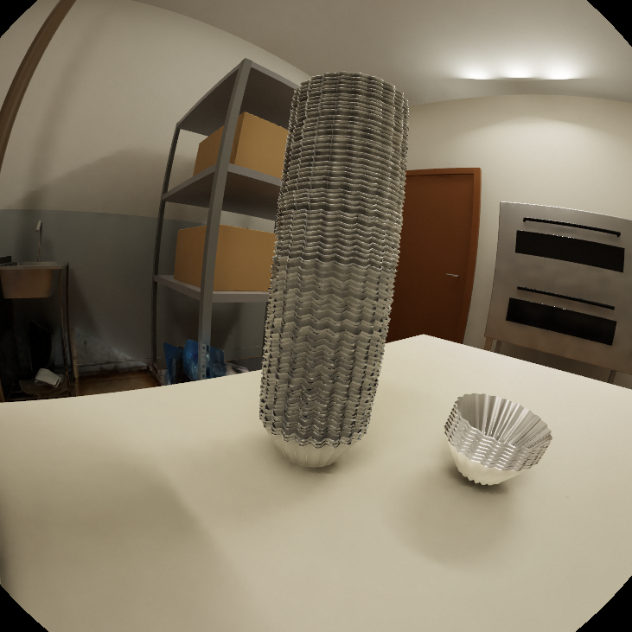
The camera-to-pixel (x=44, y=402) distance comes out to 0.113 m.
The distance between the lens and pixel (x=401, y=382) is 0.247 m.
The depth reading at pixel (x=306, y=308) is 0.101 m.
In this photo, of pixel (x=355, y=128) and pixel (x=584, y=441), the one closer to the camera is pixel (x=355, y=128).
